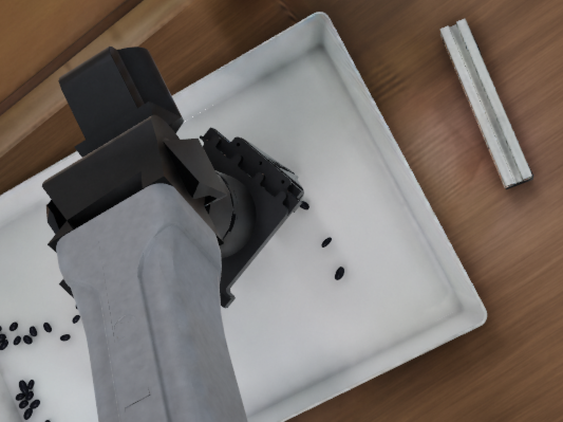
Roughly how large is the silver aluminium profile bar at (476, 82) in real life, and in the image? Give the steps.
Real size ≈ 12.4 cm
Edge pixels: (452, 25), (520, 183)
Size in the image = √((520 - 452)² + (183 - 25)²) = 172 px
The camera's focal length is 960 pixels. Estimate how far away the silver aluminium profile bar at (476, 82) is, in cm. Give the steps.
Depth = focal length × real size / size in the image = 960 × 12.4 / 172 = 69.2 cm
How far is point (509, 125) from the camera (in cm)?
67.5
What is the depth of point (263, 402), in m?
0.732
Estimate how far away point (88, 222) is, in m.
0.449
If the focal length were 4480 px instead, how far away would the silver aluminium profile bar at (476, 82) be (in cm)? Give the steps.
Depth = focal length × real size / size in the image = 4480 × 12.4 / 172 = 323.0 cm
